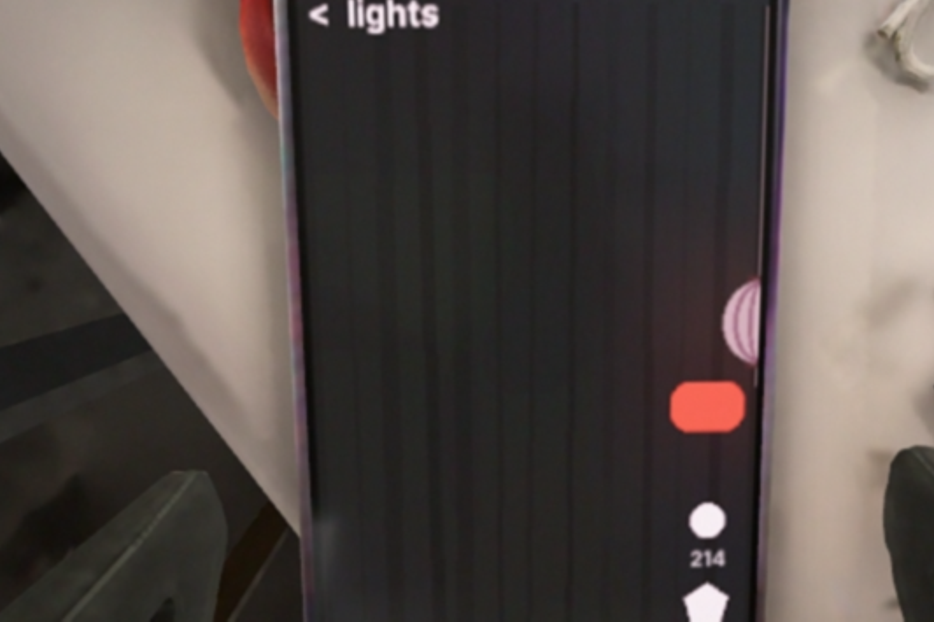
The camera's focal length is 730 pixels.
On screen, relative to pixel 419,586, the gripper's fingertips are higher.
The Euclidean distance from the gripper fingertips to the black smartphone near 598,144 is 2 inches.
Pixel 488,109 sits 2 inches from the gripper's fingertips.
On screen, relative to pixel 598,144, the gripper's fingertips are lower.
